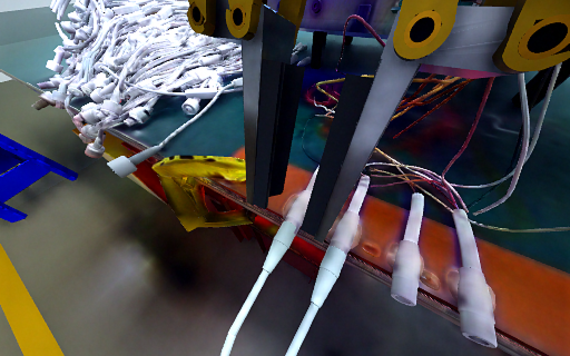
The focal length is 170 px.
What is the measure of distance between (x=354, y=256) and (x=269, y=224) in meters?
0.450

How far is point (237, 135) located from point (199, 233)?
0.874 m

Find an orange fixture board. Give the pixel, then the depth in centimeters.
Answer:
[523, 296], 10.0 centimeters

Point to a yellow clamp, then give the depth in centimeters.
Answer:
(170, 178), 16.7 centimeters

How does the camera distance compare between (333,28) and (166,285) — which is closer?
(333,28)

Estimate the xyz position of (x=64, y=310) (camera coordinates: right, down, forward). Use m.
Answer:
(-0.930, 0.560, 0.716)

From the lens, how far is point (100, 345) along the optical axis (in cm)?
64.6

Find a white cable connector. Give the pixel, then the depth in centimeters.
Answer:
[275, 251], 11.1 centimeters

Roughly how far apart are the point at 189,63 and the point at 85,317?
109.5cm

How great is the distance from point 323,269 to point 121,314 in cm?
105.1

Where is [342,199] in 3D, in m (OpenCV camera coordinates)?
(0.022, 0.008, 0.065)

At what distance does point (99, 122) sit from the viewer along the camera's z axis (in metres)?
0.227

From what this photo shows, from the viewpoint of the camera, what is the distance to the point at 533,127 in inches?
8.10

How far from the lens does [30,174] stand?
3.268ft

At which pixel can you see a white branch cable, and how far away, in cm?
(254, 290), 10.2 cm

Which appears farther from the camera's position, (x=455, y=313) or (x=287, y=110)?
(x=455, y=313)

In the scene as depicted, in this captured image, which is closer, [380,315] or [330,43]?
[330,43]

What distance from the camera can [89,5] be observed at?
353 millimetres

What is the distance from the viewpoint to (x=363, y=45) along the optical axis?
1.408ft

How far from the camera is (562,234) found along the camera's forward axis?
0.127 m

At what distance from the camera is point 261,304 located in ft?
2.331
